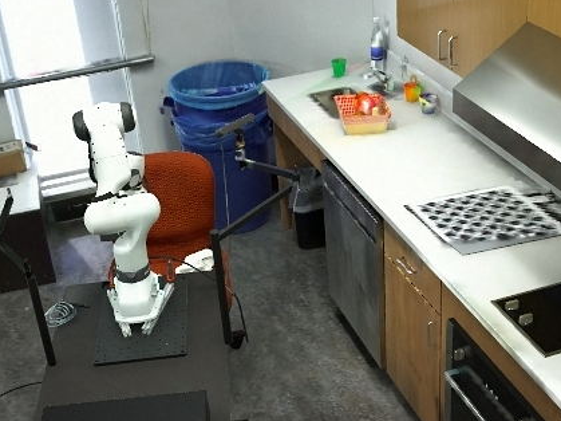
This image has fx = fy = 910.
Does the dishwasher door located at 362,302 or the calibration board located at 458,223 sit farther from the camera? The more distant is the dishwasher door.
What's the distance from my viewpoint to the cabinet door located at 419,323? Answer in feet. The depth is 10.9 ft.
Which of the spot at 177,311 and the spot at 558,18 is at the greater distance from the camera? The spot at 177,311 lies farther out.
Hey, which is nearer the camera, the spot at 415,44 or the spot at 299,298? Should be the spot at 415,44.
